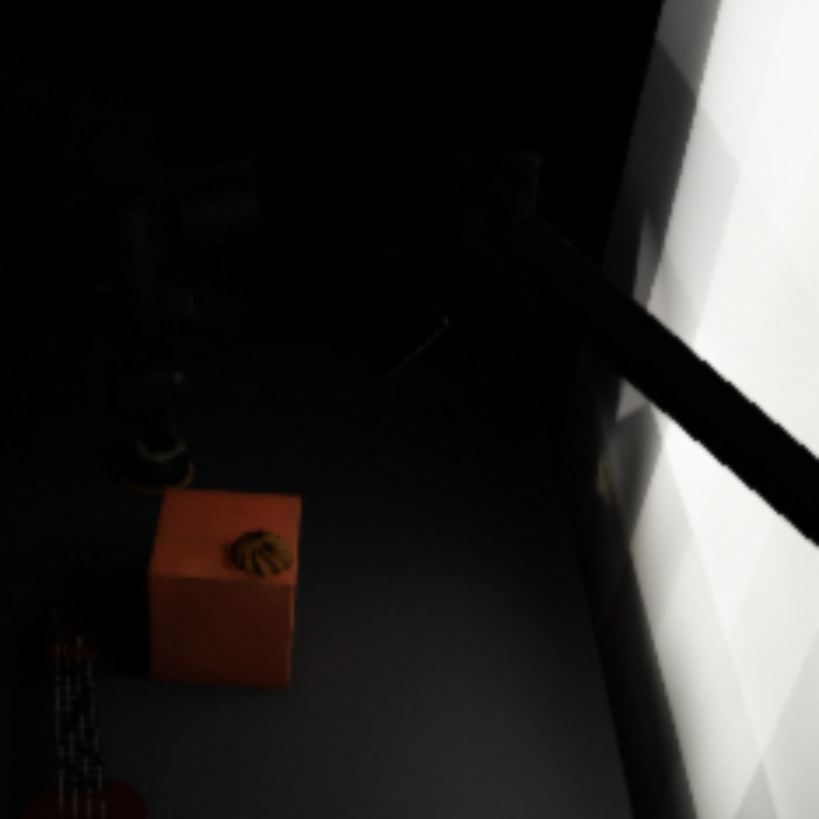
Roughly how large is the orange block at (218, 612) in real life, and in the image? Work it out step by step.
Actual span ~ 13.9 cm
Edges: (214, 685), (227, 494)
Apparent span = sqrt((227 - 214)**2 + (685 - 494)**2) = 191 px
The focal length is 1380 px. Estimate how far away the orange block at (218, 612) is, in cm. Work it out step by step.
Distance = focal length * actual span / apparent span = 1380 * 13.9 / 191 = 100.4 cm
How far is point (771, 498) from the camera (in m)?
0.454
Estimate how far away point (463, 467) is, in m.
1.233
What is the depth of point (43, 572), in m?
1.094
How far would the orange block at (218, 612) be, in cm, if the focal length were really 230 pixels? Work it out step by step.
Distance = focal length * actual span / apparent span = 230 * 13.9 / 191 = 16.7 cm
